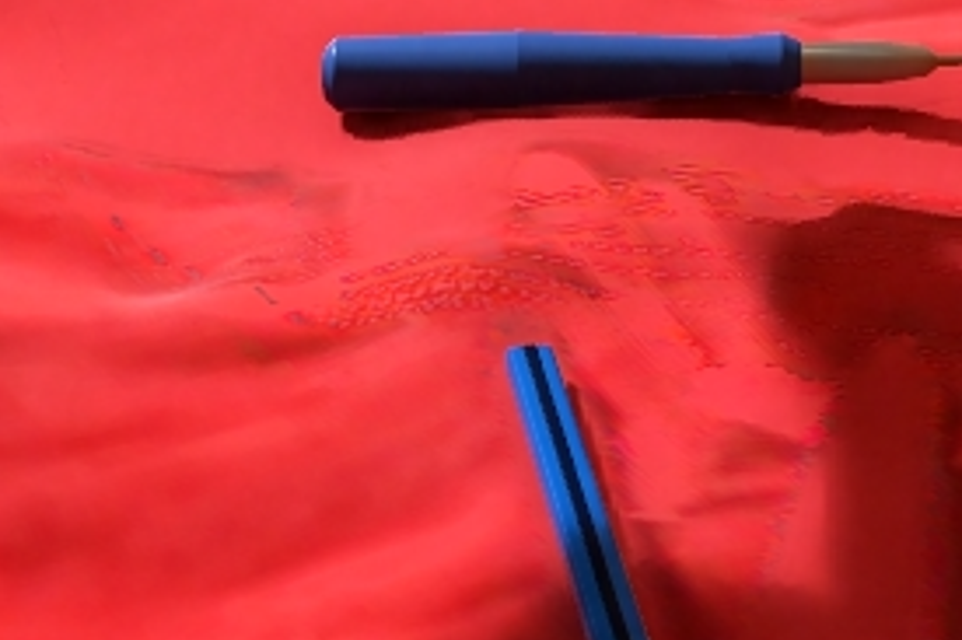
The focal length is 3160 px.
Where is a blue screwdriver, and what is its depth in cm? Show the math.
Location: (383, 61)
Opposite edges: (321, 71), (934, 71)
Span in pixels = 934 − 321 = 613 px
Actual span ≈ 9.3 cm
Depth = focal length × actual span ÷ span in pixels = 3160 × 9.3 ÷ 613 = 47.9 cm
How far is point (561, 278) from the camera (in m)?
0.428
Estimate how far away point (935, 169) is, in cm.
47.1
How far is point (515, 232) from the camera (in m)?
0.438
